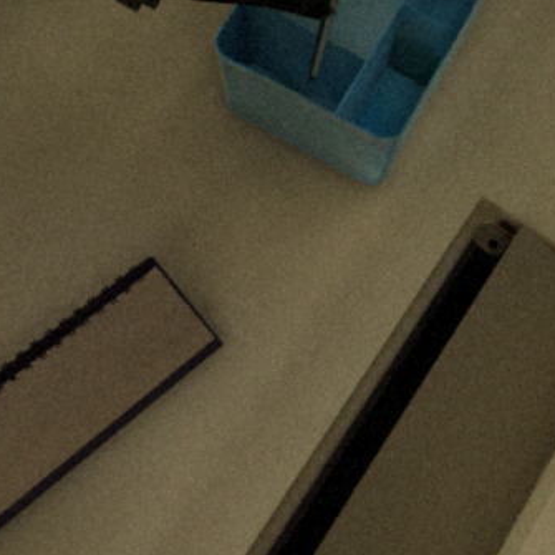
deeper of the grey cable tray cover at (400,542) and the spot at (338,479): spot at (338,479)
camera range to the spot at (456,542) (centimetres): 54.2
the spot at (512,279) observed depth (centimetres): 54.8
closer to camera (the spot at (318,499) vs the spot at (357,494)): spot at (357,494)
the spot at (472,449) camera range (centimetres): 54.3
